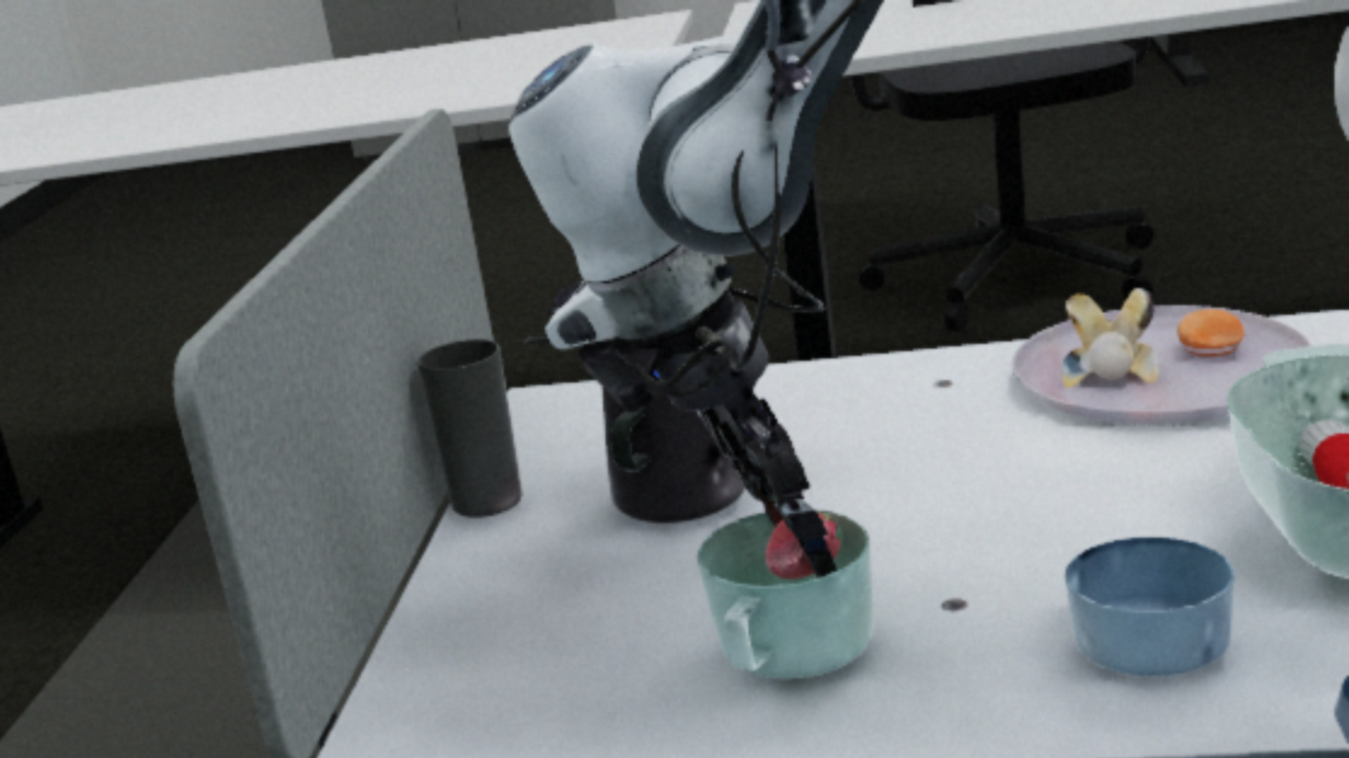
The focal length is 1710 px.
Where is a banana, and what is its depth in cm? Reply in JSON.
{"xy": [1117, 352], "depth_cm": 158.3}
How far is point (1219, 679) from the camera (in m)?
1.14
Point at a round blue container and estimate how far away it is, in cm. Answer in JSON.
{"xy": [1170, 596], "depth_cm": 122.3}
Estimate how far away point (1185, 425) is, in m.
1.51
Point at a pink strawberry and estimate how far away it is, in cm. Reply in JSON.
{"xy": [793, 558], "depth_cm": 121.6}
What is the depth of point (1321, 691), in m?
1.10
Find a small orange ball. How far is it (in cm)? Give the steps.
Position in the image: (1192, 330)
Endpoints: (1177, 332), (1244, 332)
Size in the image = 1244 - 1177 = 67 px
Real size: about 6.0 cm
Distance from the camera = focal length * real size / size in the image = 1710 * 6.0 / 67 = 153.1 cm
